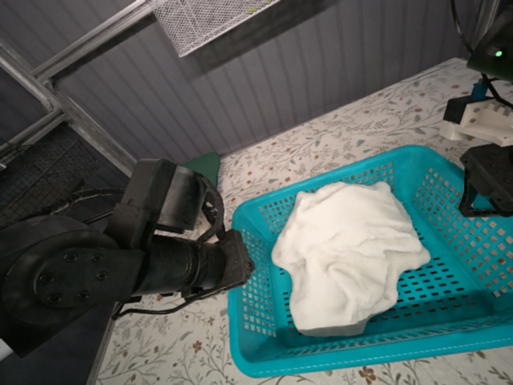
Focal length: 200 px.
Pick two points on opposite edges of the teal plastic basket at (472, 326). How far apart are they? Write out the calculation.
Physical size ~ 27.5 cm
Edges: (356, 162), (381, 363)
Size in the image = sqrt((381 - 356)**2 + (363 - 162)**2) = 203 px
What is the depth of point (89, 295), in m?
0.130
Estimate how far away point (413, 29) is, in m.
0.577
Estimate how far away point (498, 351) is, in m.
0.246
